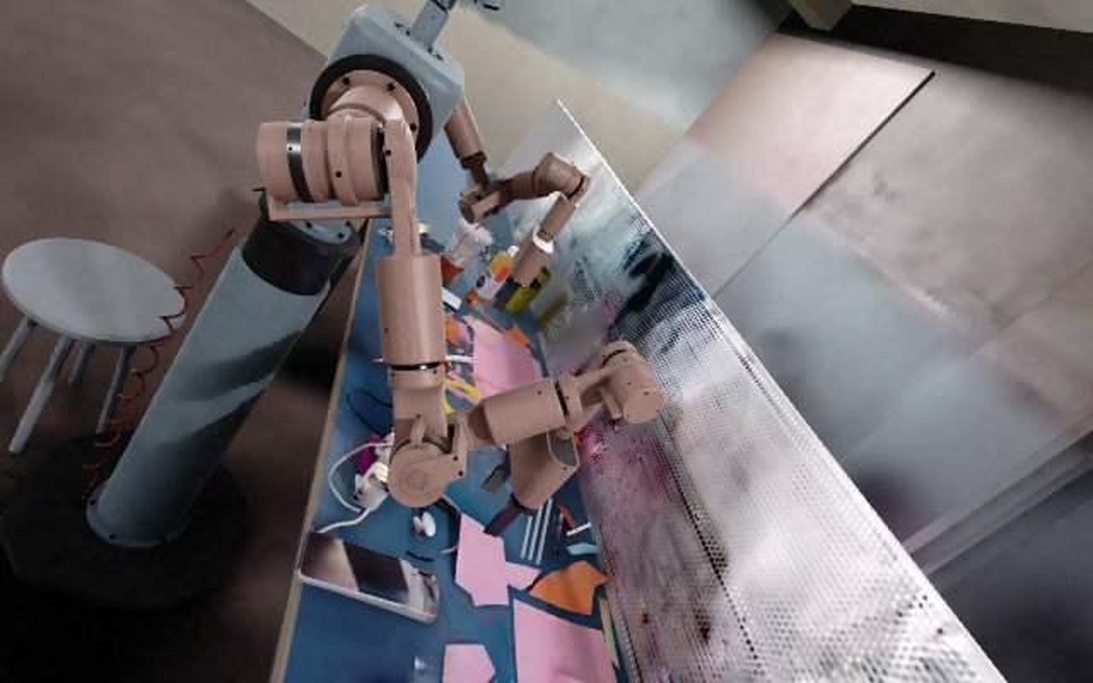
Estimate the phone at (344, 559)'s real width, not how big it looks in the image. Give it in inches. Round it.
3in
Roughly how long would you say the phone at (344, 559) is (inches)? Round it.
6in
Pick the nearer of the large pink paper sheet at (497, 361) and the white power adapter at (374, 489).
The white power adapter
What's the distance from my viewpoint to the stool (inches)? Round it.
48in
